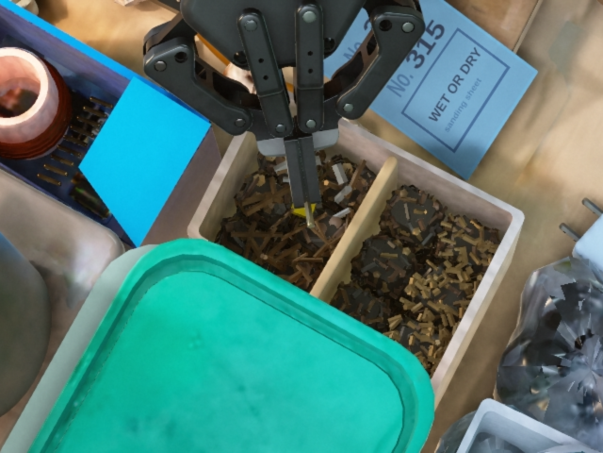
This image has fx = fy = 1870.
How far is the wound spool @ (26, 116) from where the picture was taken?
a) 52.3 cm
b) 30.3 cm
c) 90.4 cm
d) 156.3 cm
c
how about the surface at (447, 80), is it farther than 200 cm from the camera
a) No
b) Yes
a
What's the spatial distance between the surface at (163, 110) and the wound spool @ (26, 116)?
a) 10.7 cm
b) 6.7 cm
b
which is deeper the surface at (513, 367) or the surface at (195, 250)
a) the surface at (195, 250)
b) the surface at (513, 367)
b
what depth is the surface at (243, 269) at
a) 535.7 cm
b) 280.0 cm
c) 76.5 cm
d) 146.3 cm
c
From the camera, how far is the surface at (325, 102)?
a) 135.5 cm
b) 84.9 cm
b
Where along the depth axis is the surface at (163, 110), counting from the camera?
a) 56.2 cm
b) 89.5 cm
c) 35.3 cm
b
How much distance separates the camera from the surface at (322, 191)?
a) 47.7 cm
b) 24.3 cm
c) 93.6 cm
c
